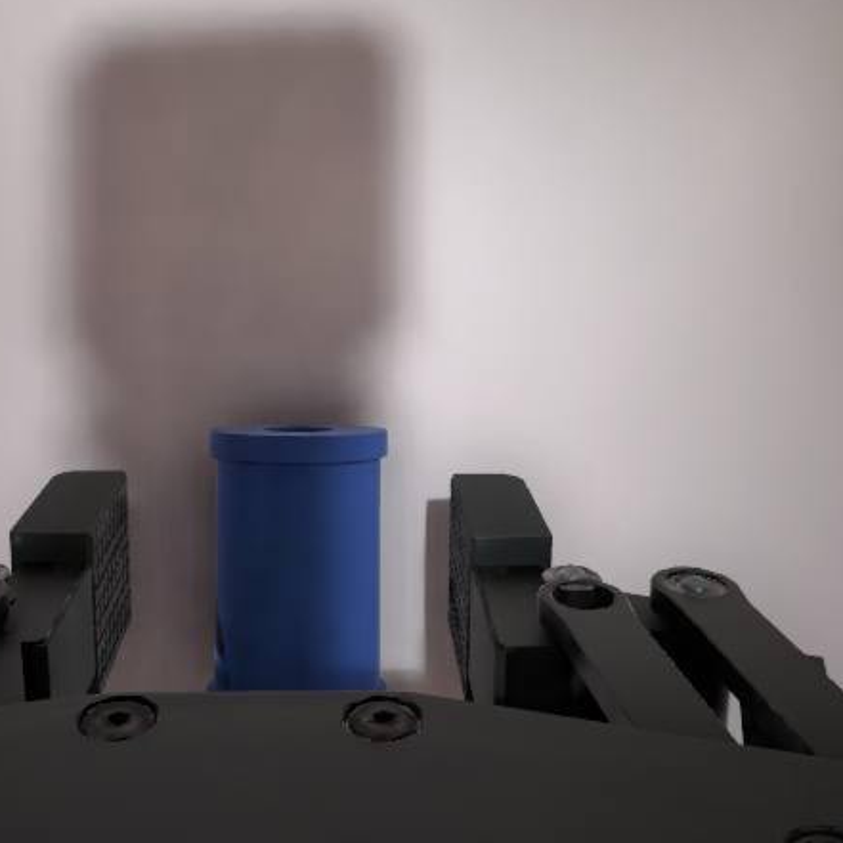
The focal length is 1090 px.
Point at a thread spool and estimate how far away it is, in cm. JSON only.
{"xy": [276, 482], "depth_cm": 12.5}
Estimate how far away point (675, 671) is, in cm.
7.8
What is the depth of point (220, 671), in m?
0.128
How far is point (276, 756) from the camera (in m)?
0.062
